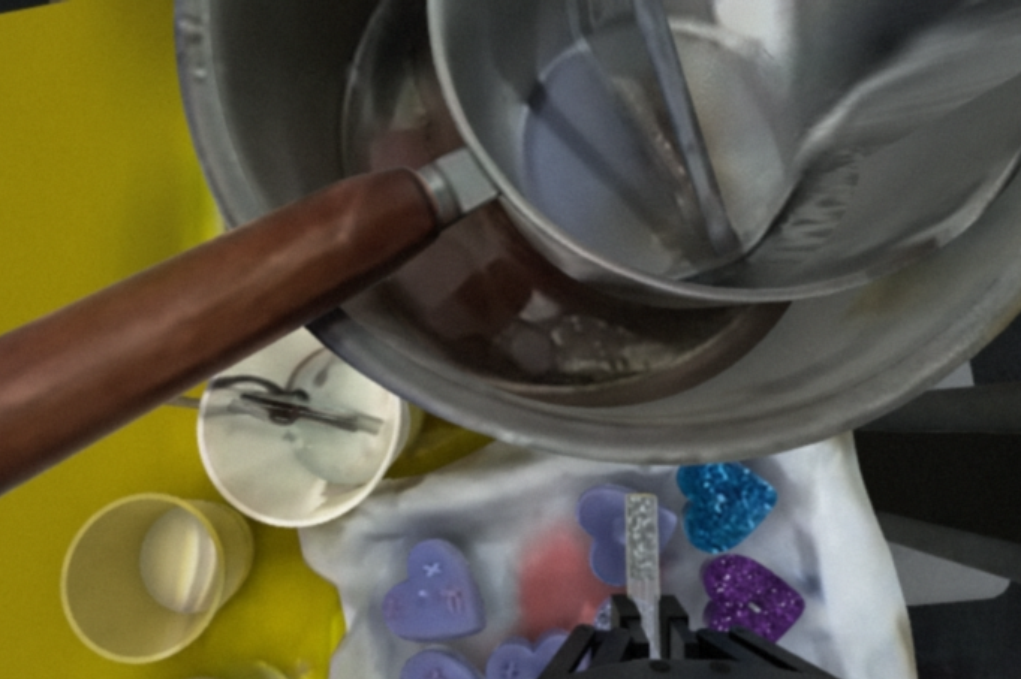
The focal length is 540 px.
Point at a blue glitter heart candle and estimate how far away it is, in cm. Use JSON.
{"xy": [722, 509], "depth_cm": 20.5}
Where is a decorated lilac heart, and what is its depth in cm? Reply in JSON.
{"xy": [436, 615], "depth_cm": 20.1}
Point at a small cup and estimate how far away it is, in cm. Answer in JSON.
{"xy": [114, 569], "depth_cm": 20.2}
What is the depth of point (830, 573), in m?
0.203
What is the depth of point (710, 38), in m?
0.153
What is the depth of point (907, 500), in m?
0.556
